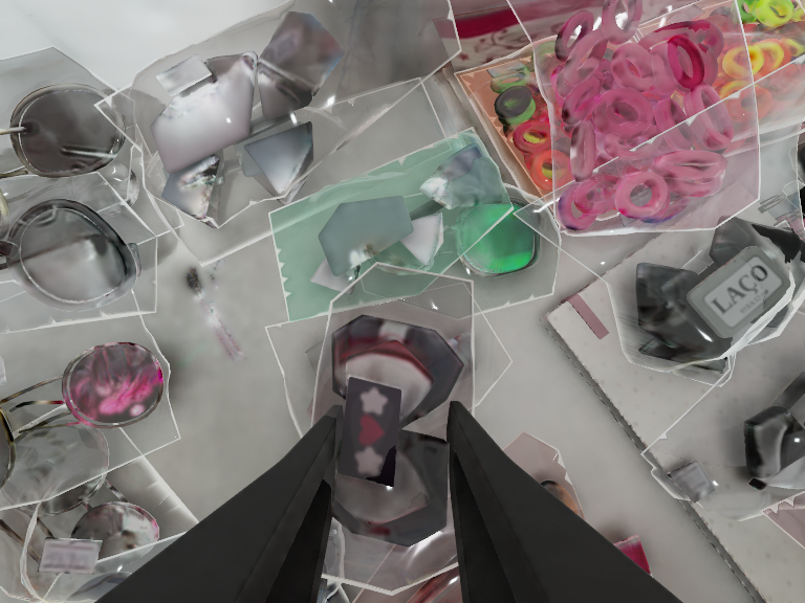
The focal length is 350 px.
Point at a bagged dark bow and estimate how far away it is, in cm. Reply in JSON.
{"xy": [396, 500], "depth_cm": 9.6}
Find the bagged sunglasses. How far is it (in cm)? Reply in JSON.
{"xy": [87, 244], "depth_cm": 15.3}
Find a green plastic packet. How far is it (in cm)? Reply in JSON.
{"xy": [400, 195], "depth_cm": 16.2}
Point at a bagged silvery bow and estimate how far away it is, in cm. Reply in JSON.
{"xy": [320, 80], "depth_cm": 14.6}
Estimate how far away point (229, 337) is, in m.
0.194
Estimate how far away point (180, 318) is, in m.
0.196
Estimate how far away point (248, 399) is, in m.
0.187
